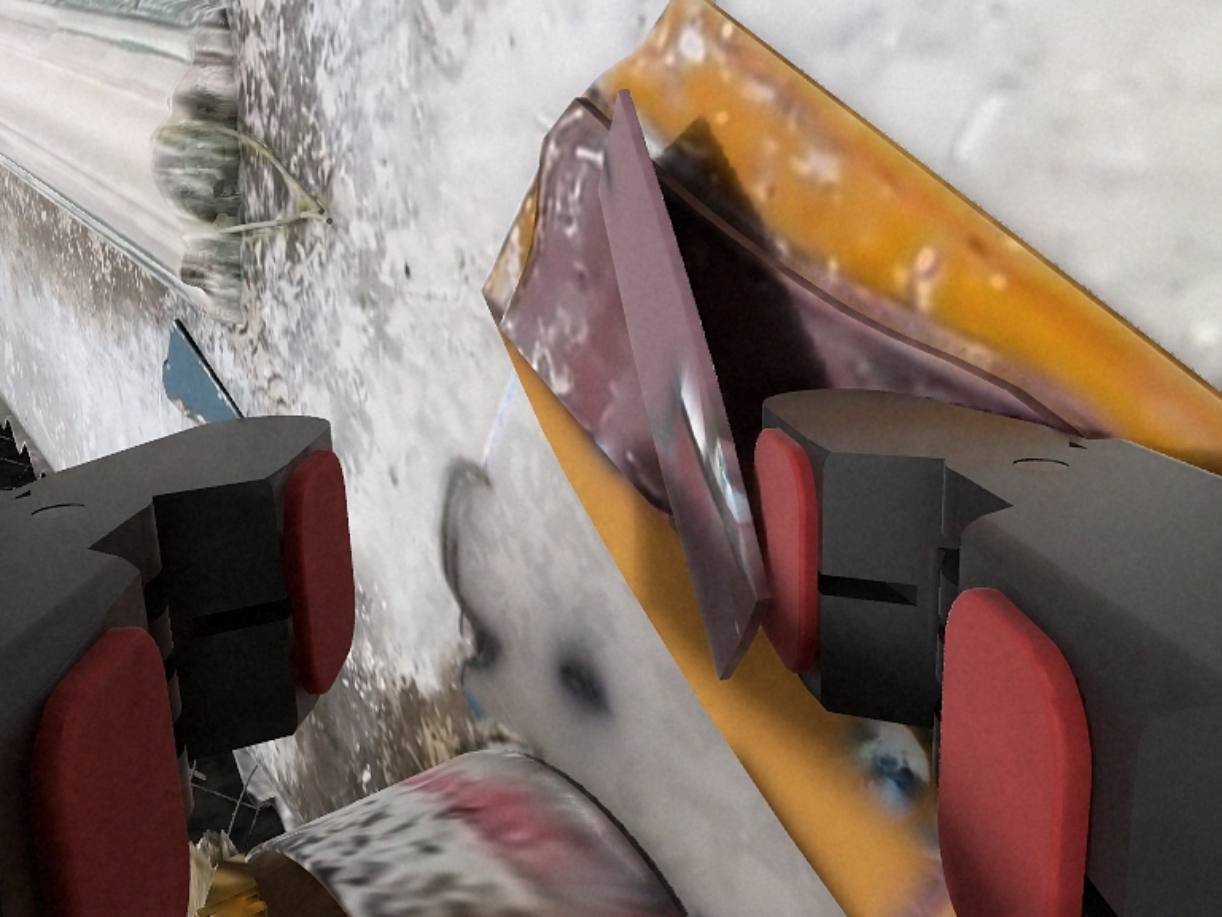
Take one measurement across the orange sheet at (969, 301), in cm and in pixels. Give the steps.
True size: about 2.3 cm
Edges: (935, 347), (1019, 237)
Apparent size = sqrt((1019 - 935)^2 + (347 - 237)^2) = 138 px
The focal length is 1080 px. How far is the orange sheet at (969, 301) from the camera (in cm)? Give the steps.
Depth = focal length * true size / apparent size = 1080 * 2.3 / 138 = 18.0 cm
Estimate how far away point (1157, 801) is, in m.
0.073
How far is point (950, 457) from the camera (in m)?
0.131
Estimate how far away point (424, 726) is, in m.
0.387
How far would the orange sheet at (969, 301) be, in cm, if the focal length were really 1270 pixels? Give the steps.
Depth = focal length * true size / apparent size = 1270 * 2.3 / 138 = 21.2 cm
